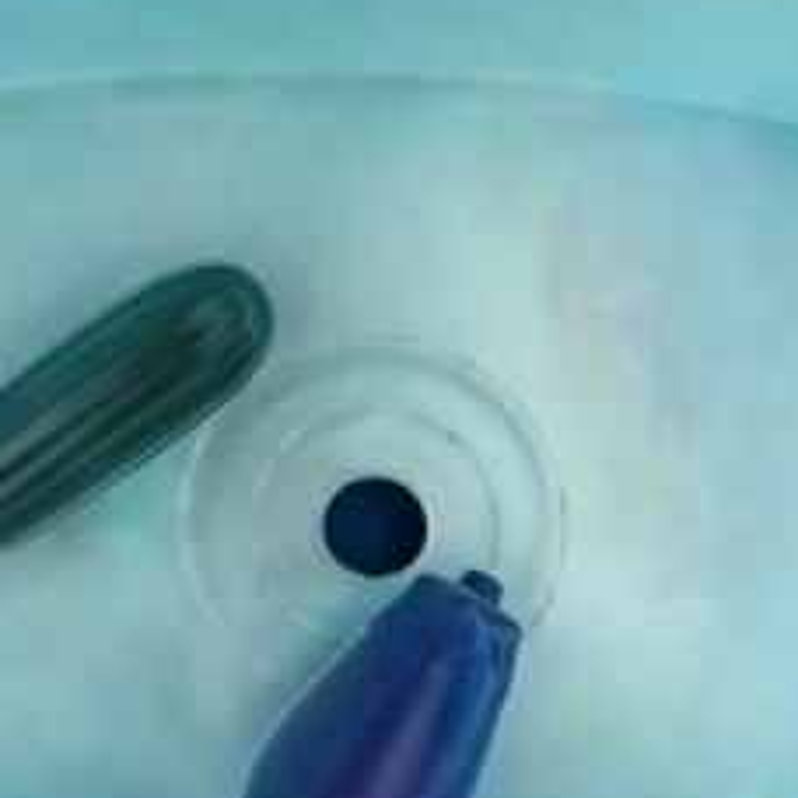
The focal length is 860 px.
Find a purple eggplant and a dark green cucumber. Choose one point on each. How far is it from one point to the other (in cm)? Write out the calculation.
Purple eggplant: at (400, 789), depth: about 11.9 cm
Dark green cucumber: at (50, 470), depth: about 11.6 cm
Gap in the image plane: about 6.8 cm
Depth gap = 11.9 - 11.6 = 0.3 cm
Distance = sqrt(gap in the image plane^2 + depth gap^2) = sqrt(6.8^2 + 0.3^2) = 6.8 cm
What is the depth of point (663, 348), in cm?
14.5
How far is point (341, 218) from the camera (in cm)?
13.7
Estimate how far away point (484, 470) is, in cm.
14.8
